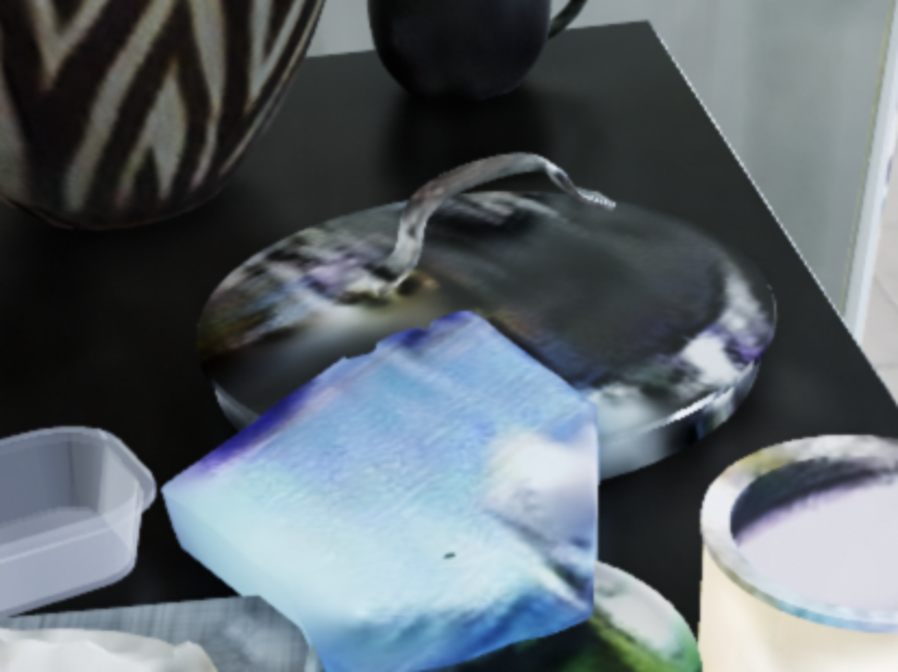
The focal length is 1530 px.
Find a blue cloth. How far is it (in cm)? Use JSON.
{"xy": [520, 440], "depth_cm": 48.3}
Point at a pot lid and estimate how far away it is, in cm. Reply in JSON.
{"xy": [607, 322], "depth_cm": 54.7}
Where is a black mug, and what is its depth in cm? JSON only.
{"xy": [470, 1], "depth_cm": 79.0}
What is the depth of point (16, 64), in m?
0.609
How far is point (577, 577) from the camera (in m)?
0.424
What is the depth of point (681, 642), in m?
0.404
